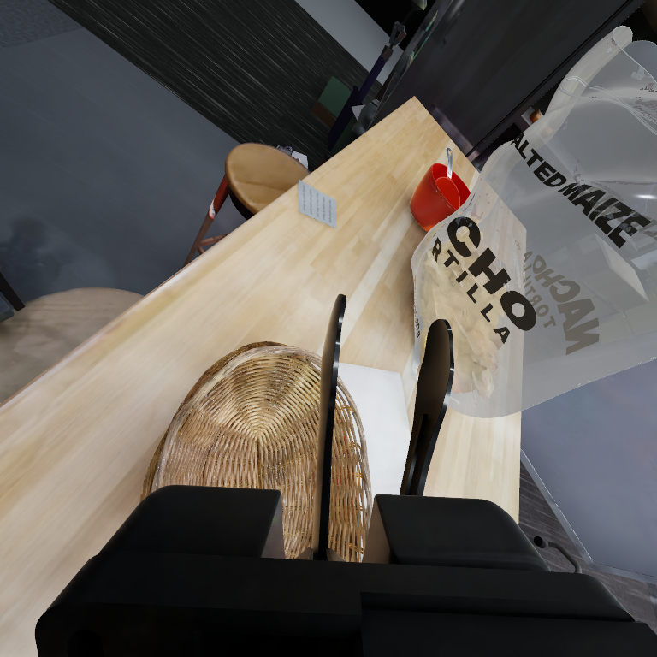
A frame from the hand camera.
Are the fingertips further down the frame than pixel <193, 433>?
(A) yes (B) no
(A) yes
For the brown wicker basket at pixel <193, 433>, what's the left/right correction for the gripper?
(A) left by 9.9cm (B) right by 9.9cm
(A) left by 9.9cm
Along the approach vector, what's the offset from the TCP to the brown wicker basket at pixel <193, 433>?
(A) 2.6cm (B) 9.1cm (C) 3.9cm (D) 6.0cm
(B) 9.1cm
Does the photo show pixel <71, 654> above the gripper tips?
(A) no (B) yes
(A) no
